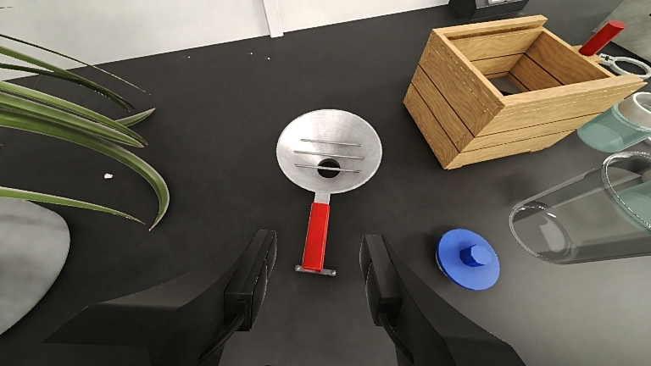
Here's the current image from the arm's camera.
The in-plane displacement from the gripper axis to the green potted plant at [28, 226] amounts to 273 millimeters to the left and 26 millimeters down.
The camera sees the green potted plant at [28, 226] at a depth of 184 millimeters.
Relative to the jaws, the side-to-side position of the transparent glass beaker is 204 millimeters to the right.
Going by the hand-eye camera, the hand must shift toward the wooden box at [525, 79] up.
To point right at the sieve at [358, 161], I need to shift 41 millimeters to the right and 20 millimeters up.
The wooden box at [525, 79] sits 279 millimeters from the camera.
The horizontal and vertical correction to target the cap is 131 millimeters to the right and 61 millimeters down.
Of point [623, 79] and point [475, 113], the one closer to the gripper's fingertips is point [475, 113].
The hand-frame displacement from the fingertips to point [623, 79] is 278 millimeters to the right, 103 millimeters up and 109 millimeters forward.
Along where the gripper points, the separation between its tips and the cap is 46 millimeters.
